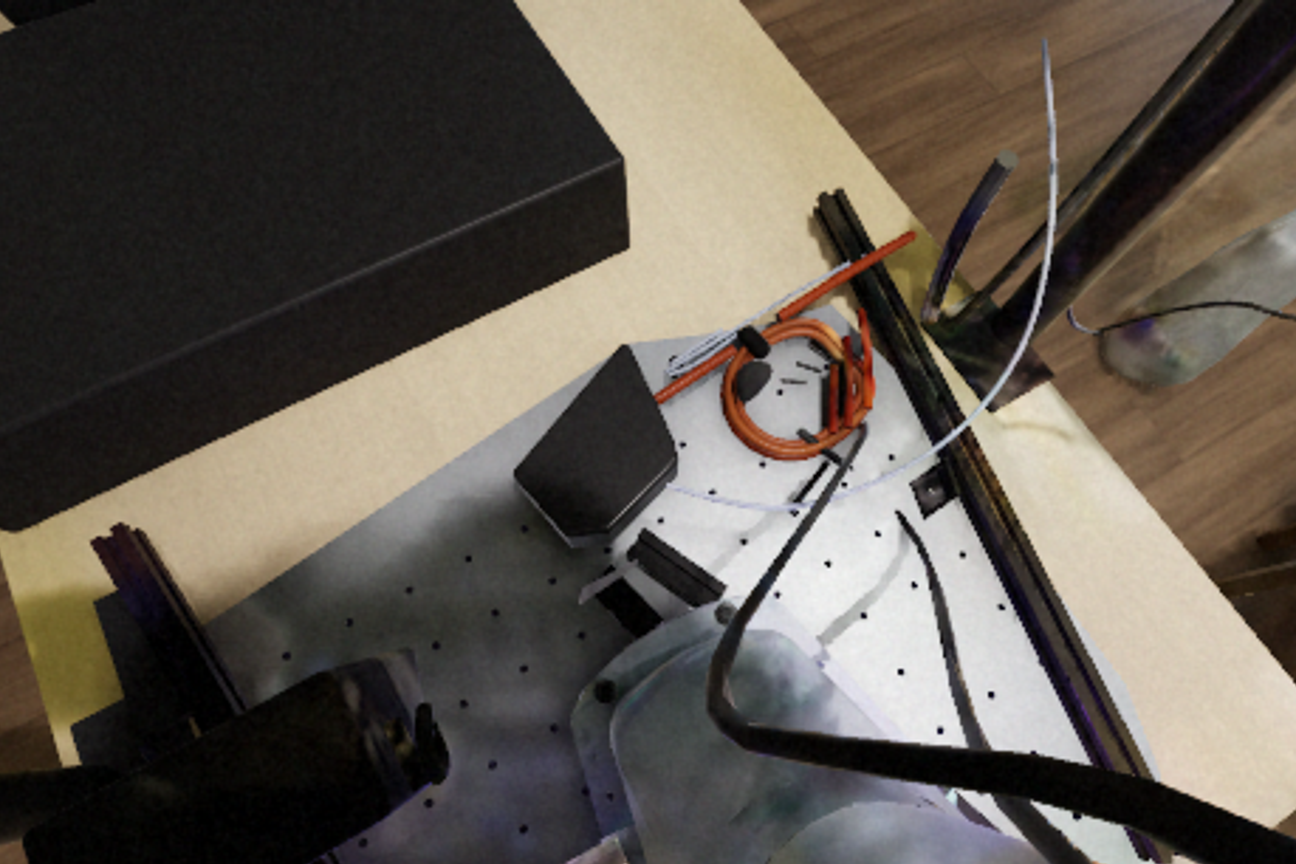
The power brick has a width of 10 cm.
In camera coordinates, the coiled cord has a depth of 44 cm.
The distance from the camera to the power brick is 41 cm.
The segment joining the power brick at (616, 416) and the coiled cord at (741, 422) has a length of 8 cm.
